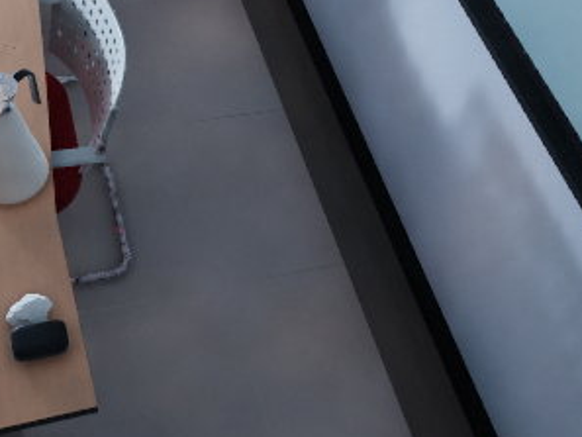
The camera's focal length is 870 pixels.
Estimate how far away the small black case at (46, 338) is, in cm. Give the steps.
True size ≈ 9.8 cm
Edges: (12, 346), (68, 334)
Size in the image = √((68 − 12)² + (346 − 334)²) = 57 px
Distance from the camera = focal length × true size ÷ size in the image = 870 × 9.8 ÷ 57 = 149.6 cm
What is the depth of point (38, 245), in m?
1.690
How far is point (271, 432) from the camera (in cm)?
229.1
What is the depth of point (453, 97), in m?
2.233
